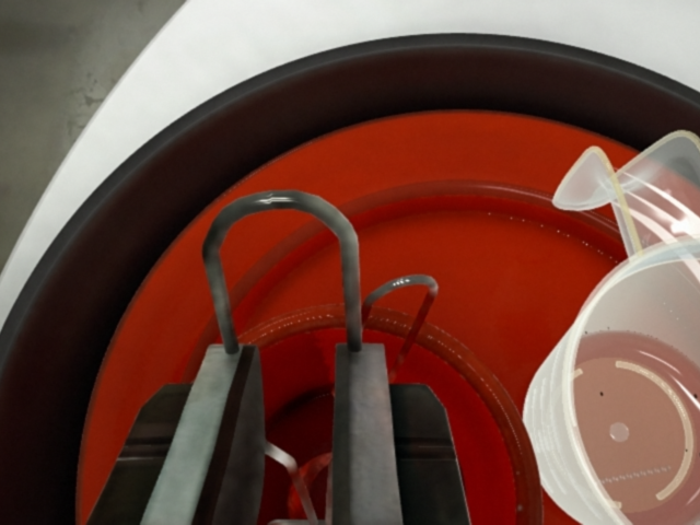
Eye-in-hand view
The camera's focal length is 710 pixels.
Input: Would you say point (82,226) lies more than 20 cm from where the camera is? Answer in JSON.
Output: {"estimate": true}
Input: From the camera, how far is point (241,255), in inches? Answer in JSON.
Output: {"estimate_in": 10.1}
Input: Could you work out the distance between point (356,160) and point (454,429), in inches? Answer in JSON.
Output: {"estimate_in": 4.1}
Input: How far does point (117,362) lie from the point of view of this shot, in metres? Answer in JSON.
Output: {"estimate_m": 0.241}
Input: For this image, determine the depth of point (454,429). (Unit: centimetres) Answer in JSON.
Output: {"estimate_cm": 22.4}
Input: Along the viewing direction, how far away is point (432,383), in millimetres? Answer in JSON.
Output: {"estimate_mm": 204}
